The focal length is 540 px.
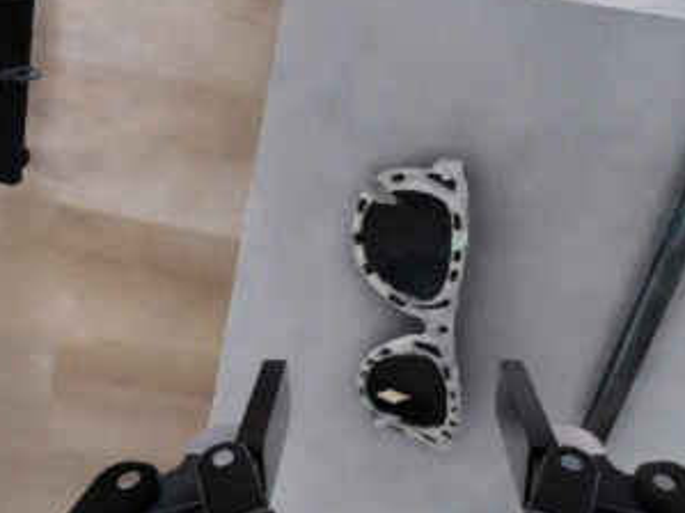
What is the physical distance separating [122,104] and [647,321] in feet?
2.53

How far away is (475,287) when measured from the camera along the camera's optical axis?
8.42 inches

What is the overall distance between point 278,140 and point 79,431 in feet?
3.31

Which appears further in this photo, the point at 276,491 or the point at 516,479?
the point at 276,491

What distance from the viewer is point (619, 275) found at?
0.21 m

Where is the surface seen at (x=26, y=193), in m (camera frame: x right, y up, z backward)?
(-0.482, 0.104, -0.856)

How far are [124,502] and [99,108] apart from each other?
2.586ft

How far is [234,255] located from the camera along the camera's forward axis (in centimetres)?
87.0

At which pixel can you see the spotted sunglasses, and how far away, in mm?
(399, 237), 196 mm

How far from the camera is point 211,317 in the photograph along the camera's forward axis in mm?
918

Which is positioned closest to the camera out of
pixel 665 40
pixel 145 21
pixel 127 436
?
pixel 665 40

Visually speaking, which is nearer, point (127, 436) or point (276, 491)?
point (276, 491)

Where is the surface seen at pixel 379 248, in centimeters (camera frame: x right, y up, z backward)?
(1.4, 0.4, -20.0)

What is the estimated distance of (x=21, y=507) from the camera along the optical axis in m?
1.12

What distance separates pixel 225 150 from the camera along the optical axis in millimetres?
802

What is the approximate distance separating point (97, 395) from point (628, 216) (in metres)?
0.99

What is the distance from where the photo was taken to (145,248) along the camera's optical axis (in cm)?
87.8

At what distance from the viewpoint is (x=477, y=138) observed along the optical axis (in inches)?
7.48
